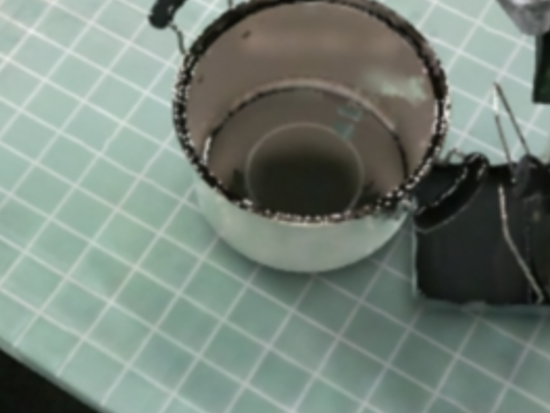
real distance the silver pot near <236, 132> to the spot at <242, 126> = 0.4 in.
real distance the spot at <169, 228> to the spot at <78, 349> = 5.5 in.
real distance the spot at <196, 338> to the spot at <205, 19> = 13.3 in.
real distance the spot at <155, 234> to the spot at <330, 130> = 7.7 in.
